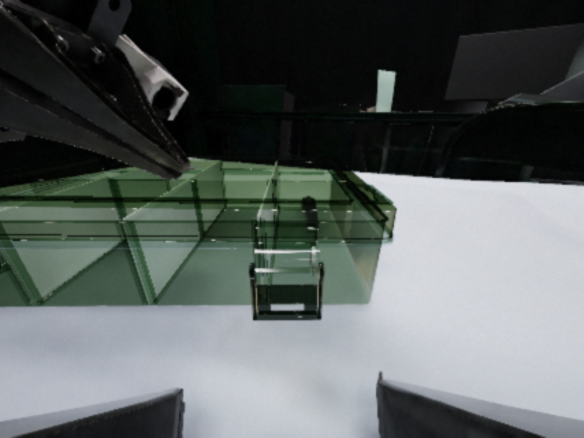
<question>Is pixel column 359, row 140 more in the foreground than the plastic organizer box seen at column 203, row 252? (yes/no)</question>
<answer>no</answer>
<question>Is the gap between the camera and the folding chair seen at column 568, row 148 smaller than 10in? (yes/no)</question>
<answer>no</answer>
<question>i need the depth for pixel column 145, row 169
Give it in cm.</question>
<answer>11.9cm</answer>
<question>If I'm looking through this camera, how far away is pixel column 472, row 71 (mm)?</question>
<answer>1326mm</answer>
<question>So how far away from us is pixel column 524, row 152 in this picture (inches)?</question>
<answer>27.9in</answer>
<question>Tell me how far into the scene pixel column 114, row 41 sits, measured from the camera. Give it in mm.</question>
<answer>134mm</answer>
